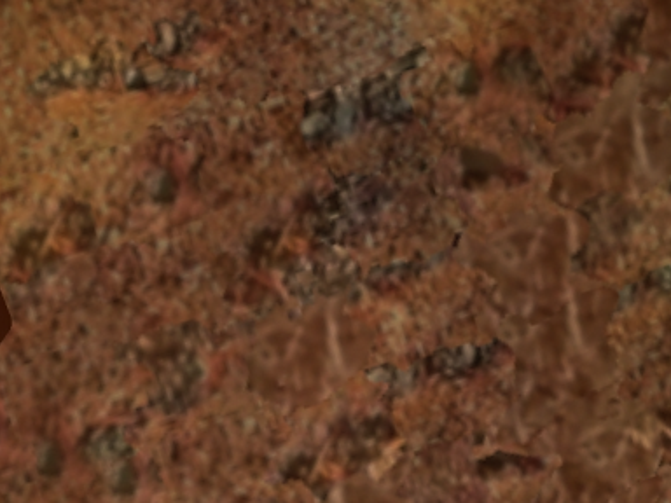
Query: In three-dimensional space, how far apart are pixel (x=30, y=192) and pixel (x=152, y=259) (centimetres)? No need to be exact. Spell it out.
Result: thirteen centimetres
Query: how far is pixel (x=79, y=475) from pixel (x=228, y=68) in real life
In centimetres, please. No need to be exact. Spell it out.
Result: thirty-nine centimetres
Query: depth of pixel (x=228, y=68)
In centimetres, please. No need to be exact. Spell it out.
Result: sixty-four centimetres
